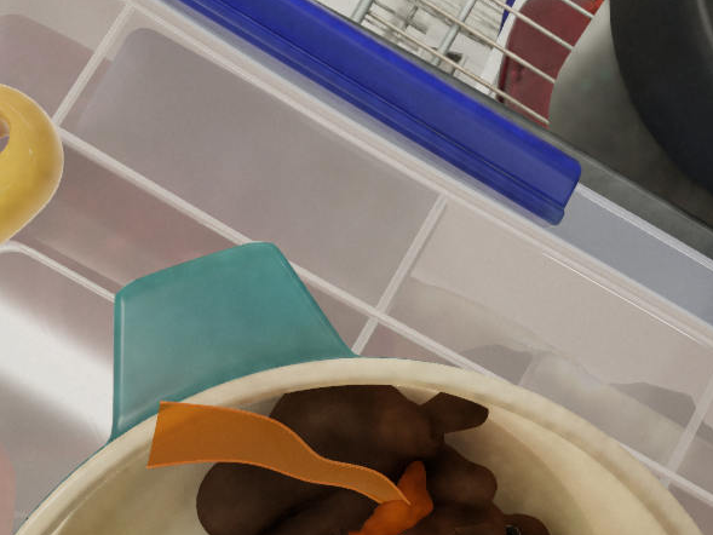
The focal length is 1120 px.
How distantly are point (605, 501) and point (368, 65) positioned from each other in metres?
0.096

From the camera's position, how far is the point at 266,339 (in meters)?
0.162

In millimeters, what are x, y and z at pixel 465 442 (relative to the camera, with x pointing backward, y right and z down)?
(-218, 21, 34)

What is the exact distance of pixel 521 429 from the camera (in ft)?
0.633

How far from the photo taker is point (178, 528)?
0.211m

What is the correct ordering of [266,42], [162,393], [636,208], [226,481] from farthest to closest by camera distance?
[636,208] → [266,42] → [226,481] → [162,393]

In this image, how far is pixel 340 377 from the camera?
159mm

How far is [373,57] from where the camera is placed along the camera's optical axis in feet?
0.733

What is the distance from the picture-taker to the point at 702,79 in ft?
0.949

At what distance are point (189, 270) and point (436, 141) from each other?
0.250 ft

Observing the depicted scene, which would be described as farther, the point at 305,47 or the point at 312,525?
the point at 305,47

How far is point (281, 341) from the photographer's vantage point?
0.162m

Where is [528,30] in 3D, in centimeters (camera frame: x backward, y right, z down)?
(-97.5, 15.0, -20.6)

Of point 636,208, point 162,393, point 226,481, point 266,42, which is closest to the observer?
point 162,393

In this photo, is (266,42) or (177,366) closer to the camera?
(177,366)

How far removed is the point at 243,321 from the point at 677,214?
0.580 ft

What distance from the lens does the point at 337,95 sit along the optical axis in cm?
22.0

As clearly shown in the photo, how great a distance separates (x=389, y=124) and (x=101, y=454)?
95 millimetres

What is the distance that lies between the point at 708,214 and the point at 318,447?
293 mm

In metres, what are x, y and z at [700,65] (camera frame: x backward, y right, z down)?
(-0.288, 0.089, -0.052)

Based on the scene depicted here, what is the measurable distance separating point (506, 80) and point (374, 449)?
2.698 feet

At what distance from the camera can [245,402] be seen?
15.9 centimetres
